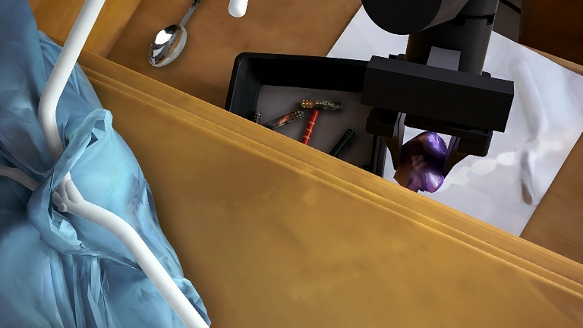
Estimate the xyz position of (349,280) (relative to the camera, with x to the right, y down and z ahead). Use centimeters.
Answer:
(2.6, 5.2, 33.0)

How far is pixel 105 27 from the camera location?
85.3 centimetres

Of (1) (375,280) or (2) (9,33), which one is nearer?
(2) (9,33)

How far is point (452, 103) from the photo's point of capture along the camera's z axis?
0.452 metres

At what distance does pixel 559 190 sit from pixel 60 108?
584mm

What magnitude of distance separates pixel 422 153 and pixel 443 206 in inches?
10.69

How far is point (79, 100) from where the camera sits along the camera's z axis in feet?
1.081

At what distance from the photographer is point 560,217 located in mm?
747

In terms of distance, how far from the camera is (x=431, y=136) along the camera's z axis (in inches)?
24.81

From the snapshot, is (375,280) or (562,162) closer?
(375,280)

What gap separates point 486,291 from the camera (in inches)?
12.61

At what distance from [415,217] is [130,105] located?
0.152 meters

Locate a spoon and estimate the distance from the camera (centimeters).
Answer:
(166, 51), 86.7 centimeters

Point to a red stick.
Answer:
(311, 121)

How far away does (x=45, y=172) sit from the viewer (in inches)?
10.79

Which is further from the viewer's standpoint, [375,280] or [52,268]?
[375,280]

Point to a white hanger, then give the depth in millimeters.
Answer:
[130,238], 277 millimeters

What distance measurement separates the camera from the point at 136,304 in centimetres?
28.3

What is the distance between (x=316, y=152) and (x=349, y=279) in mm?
66

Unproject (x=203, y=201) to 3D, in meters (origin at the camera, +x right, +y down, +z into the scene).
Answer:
(-0.042, 0.018, 0.351)

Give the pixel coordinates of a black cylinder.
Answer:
[335, 152]
